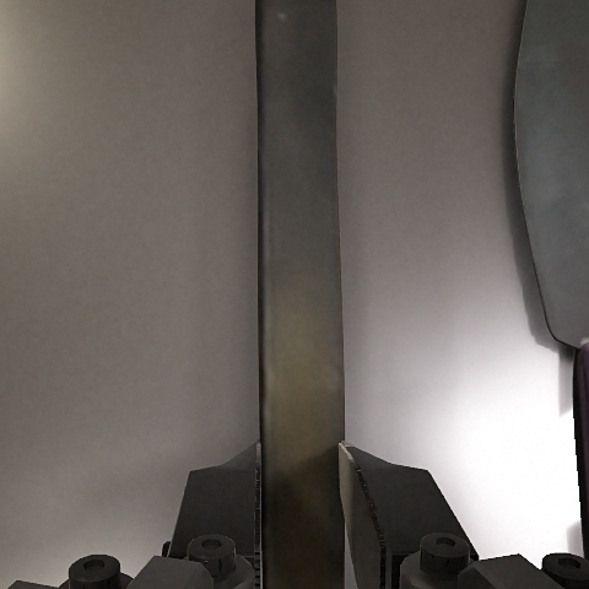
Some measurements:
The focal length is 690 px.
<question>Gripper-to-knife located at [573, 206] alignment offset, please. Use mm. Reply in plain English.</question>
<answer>For a straight-on approach to the knife located at [573, 206], shift the end effector 79 millimeters to the right and 50 millimeters up.</answer>
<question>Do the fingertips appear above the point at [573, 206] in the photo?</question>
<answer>No.</answer>
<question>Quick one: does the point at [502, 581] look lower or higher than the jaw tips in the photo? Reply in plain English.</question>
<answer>The point at [502, 581] is lower in the photo.</answer>
